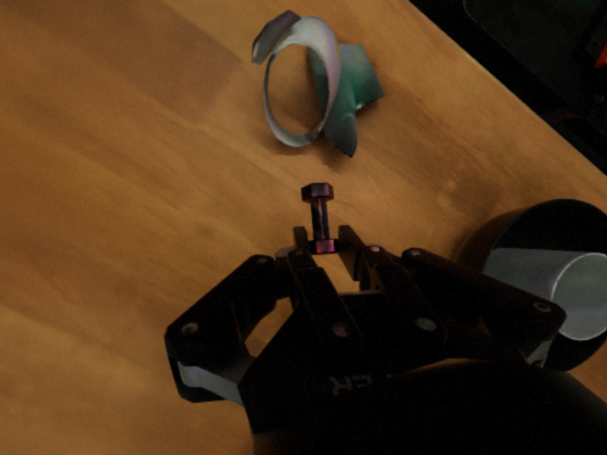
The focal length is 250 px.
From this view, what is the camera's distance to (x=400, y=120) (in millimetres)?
270

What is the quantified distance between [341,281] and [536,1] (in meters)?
0.38

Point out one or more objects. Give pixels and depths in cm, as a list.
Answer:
- small dark dumbbell [318,204]: 17.0 cm
- teal white ring [346,90]: 23.1 cm

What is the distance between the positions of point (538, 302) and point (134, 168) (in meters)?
0.28

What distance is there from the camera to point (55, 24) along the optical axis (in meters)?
0.20

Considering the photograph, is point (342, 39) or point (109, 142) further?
point (342, 39)

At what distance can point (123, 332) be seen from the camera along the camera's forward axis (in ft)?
0.77

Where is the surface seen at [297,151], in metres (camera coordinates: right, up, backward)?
(-0.007, 0.076, -0.251)

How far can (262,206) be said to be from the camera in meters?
0.25

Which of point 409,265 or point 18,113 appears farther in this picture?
point 18,113

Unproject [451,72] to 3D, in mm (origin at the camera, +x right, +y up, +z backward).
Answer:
(157, 167, -277)

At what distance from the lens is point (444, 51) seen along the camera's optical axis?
273 millimetres

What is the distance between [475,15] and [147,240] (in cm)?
41.5

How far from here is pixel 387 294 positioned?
92 millimetres

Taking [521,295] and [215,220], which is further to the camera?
[215,220]

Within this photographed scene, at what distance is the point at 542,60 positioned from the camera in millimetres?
302

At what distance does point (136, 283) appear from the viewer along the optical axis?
9.11 inches

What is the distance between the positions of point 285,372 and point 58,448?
335mm
